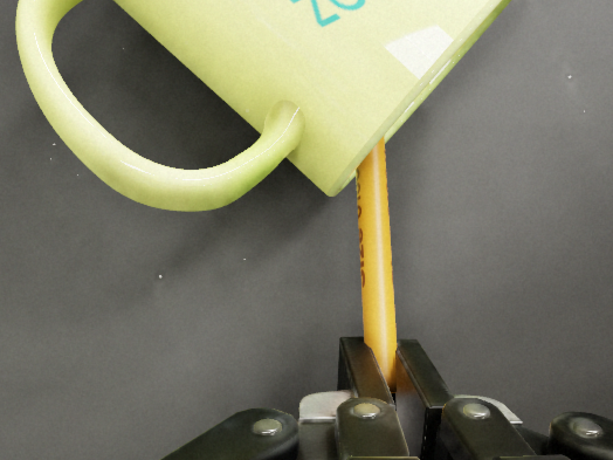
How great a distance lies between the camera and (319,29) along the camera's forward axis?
0.454ft

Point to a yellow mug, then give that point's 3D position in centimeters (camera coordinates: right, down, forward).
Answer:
(259, 35), at (-1.0, -4.0, 14.5)

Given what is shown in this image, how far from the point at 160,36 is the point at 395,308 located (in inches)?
4.03

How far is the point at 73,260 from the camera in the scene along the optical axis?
7.82 inches

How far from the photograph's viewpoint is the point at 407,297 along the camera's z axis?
209 millimetres

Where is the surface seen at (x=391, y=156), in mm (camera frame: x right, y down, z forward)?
(26, -23, 215)

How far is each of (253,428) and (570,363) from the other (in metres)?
0.130

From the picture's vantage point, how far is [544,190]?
21.9cm

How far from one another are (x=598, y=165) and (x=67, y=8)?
0.164 meters

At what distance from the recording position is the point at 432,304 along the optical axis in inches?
8.25

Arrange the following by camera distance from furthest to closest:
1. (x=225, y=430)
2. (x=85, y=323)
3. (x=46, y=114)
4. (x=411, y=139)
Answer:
(x=411, y=139) → (x=85, y=323) → (x=46, y=114) → (x=225, y=430)

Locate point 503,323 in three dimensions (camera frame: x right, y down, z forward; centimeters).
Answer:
(6.0, 2.9, 21.1)

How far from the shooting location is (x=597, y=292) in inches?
8.52

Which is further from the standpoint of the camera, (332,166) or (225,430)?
(332,166)

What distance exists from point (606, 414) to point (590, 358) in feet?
0.057

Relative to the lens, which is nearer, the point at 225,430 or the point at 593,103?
the point at 225,430

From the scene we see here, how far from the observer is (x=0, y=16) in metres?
0.207

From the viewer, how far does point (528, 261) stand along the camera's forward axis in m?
0.215
